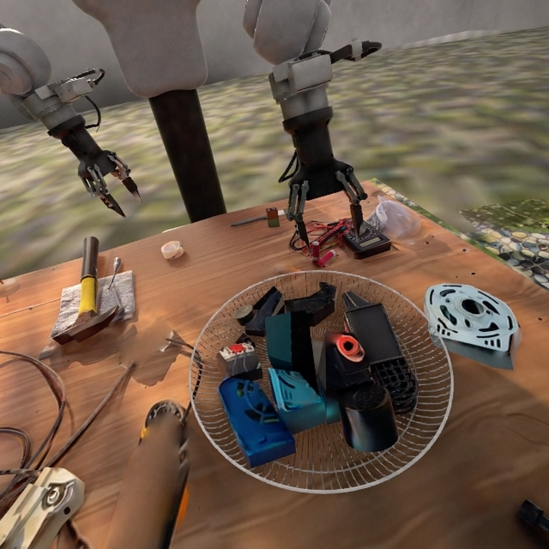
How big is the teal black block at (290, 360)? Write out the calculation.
Physical size ≈ 15.8 cm
Opposite edges: (282, 314), (303, 430)
Apparent size = √((303 - 282)² + (430 - 314)²) = 118 px
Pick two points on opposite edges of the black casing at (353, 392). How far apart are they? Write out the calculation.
Physical size ≈ 15.0 cm
Opposite edges: (338, 332), (368, 452)
Apparent size = √((368 - 338)² + (452 - 332)²) = 124 px
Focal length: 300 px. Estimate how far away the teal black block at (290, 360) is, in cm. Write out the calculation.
Depth = focal length · physical size / apparent size = 300 · 15.8 / 118 = 40.2 cm
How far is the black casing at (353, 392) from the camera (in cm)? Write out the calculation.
Depth = focal length · physical size / apparent size = 300 · 15.0 / 124 = 36.3 cm
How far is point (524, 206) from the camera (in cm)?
151.9
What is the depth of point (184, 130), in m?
0.81
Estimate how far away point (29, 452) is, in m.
0.41
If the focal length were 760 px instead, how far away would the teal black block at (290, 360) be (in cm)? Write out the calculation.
Depth = focal length · physical size / apparent size = 760 · 15.8 / 118 = 101.8 cm
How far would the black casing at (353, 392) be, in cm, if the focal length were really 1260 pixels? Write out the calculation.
Depth = focal length · physical size / apparent size = 1260 · 15.0 / 124 = 152.4 cm
